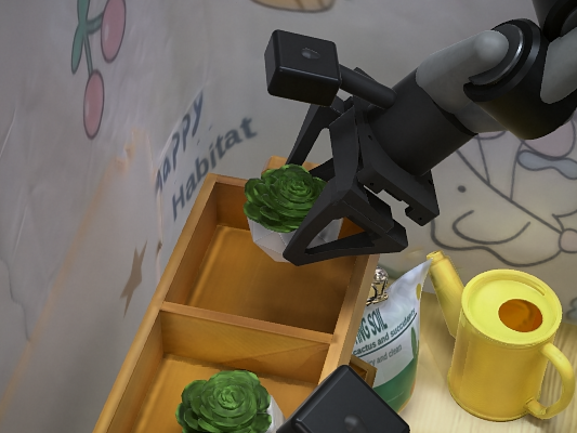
Is the gap between the camera and the yellow watering can at <488, 335> smaller than 700 mm?
(A) Yes (B) No
(B) No
the surface at <358, 145> vs the surface at <398, 366>, which is further away
(A) the surface at <398, 366> (B) the surface at <358, 145>
(A) the surface at <398, 366>
How far does the camera sit from the surface at <323, 43>?
(A) 851 mm (B) 1798 mm (C) 403 mm
(A) 851 mm
Which sits closer to the camera, the surface at <371, 205> or the surface at <233, 263>, in this frame?
(A) the surface at <233, 263> (B) the surface at <371, 205>
(B) the surface at <371, 205>
Which is closer to the camera if you compare the surface at <479, 383> and the surface at <428, 91>?
(A) the surface at <479, 383> (B) the surface at <428, 91>
(B) the surface at <428, 91>
